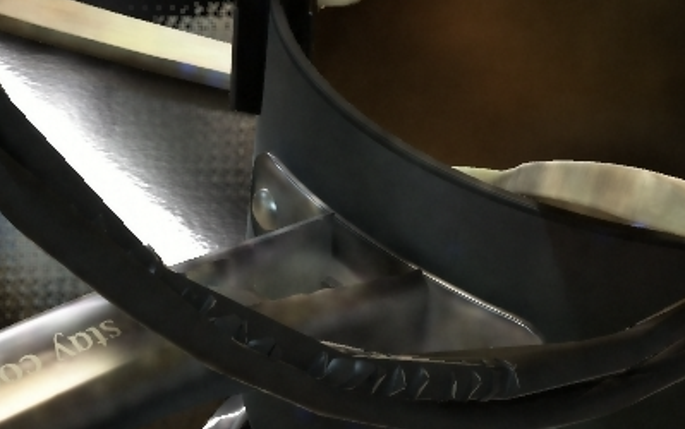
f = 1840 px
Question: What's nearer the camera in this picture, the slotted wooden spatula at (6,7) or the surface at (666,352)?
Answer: The surface at (666,352)

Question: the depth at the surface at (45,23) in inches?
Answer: 26.6 inches

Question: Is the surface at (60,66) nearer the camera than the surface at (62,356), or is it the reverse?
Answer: The surface at (62,356)

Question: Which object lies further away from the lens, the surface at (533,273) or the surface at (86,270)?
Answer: The surface at (533,273)

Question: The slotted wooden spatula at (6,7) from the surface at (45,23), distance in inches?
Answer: 0.7 inches

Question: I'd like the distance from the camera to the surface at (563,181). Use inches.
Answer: 11.7 inches

